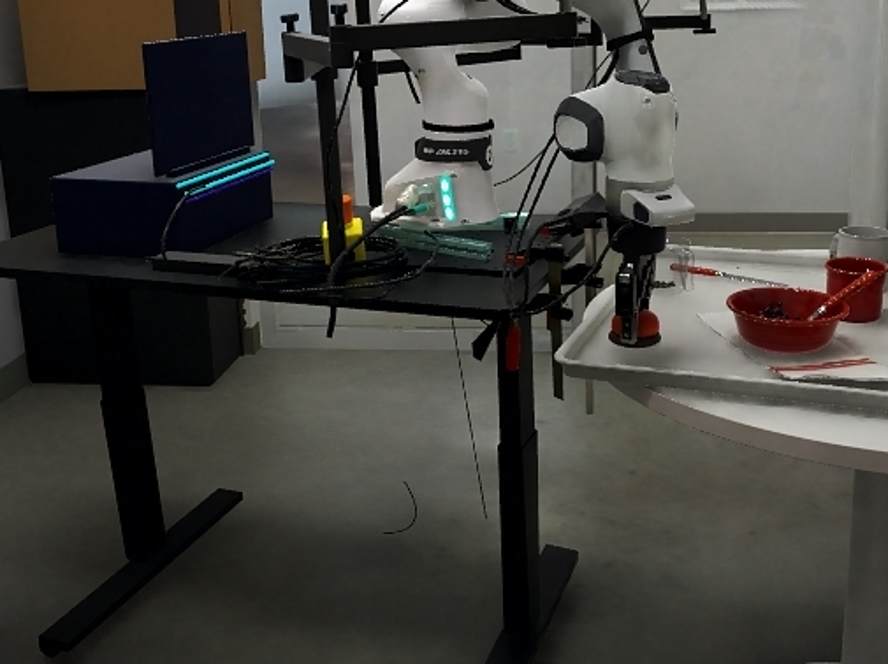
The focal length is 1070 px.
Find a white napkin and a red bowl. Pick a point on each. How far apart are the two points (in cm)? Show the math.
White napkin: pixel (846, 368), depth: about 138.3 cm
Red bowl: pixel (800, 341), depth: about 142.6 cm
Offset across the image: about 5.5 cm
Depth offset = 142.6 - 138.3 = 4.3 cm
Straight-line distance = sqrt(offset across the image^2 + depth offset^2) = sqrt(5.5^2 + 4.3^2) = 7.0 cm
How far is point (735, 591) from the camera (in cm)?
220.1
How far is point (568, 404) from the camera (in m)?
3.173
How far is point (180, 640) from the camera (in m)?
2.086
